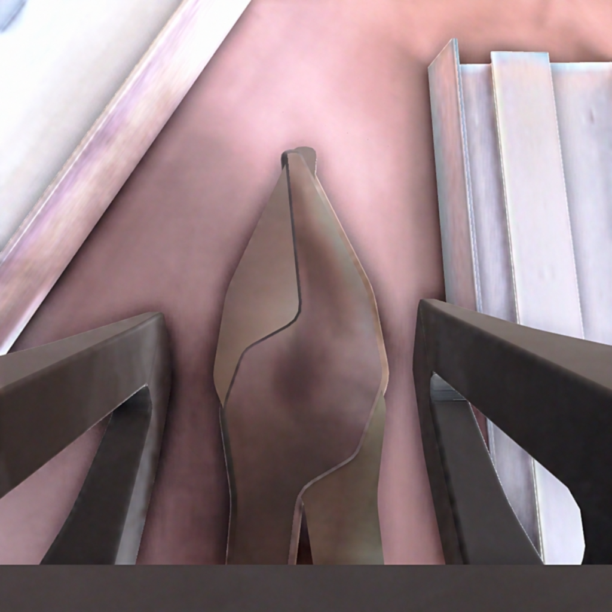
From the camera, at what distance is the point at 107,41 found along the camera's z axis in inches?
4.95

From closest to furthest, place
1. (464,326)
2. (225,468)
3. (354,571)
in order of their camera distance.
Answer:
1. (354,571)
2. (464,326)
3. (225,468)

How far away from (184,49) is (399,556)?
0.098m

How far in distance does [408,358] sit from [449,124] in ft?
0.148

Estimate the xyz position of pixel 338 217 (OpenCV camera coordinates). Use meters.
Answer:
(0.006, -0.017, 0.121)

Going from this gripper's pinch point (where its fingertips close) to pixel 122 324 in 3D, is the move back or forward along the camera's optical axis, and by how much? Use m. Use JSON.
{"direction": "back", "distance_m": 0.018}

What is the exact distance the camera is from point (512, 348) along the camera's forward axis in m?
0.062

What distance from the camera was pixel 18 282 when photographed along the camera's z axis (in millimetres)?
102

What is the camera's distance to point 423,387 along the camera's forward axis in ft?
0.331

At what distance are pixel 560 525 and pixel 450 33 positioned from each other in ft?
0.322

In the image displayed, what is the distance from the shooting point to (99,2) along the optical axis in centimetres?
12.7

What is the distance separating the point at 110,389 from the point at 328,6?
0.094 metres

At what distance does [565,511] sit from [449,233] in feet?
0.173

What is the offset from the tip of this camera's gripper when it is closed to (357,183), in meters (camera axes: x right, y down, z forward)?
(0.013, -0.030, 0.013)

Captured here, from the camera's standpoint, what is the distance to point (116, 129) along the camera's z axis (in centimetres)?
10.4

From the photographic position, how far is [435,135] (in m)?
0.123

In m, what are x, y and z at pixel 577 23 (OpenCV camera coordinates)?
(0.057, -0.060, 0.131)

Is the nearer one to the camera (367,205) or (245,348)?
(245,348)

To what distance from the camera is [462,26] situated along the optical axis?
130mm

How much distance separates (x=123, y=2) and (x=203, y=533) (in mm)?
106

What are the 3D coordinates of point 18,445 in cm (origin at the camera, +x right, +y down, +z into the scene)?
(-2.6, 1.3, 5.7)

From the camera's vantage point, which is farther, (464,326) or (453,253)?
(453,253)

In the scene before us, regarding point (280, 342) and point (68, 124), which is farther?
point (68, 124)

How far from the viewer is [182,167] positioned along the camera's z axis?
4.81 inches

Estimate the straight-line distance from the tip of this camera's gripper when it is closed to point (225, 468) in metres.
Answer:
0.026

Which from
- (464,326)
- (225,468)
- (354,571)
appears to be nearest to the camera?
(354,571)

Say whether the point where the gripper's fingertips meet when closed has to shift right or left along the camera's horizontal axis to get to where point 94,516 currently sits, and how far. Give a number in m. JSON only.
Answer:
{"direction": "left", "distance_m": 0.027}
